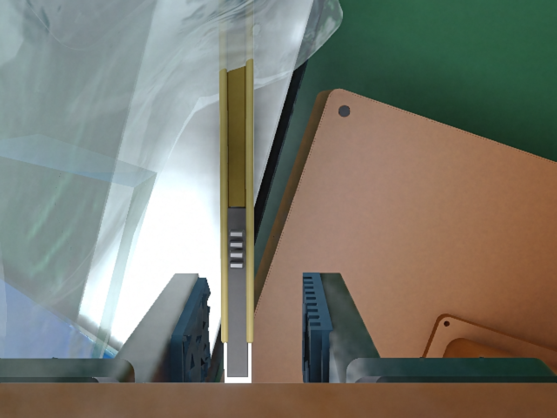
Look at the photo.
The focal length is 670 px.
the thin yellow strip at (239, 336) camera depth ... 21.8 cm.
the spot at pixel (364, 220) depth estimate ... 71.4 cm.
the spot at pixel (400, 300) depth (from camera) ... 72.8 cm.
